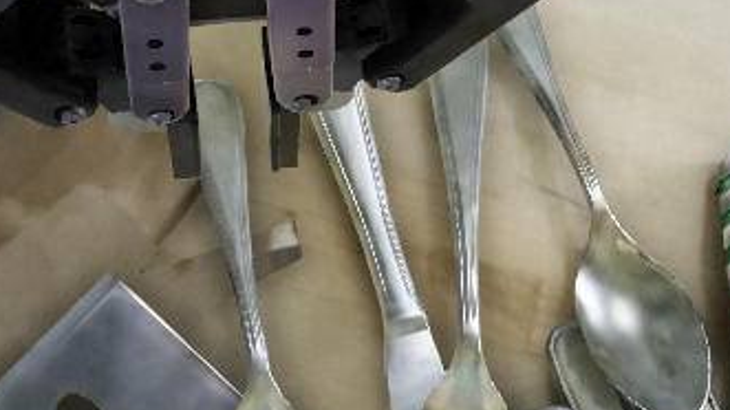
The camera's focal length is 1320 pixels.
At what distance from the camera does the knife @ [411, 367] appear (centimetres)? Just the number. 37.6
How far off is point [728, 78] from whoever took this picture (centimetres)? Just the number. 42.4
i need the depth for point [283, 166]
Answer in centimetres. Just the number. 31.7
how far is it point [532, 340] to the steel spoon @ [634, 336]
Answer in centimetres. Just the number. 2.9
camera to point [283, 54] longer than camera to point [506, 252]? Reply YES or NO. NO.
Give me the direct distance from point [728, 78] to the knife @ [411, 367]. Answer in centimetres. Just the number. 14.4
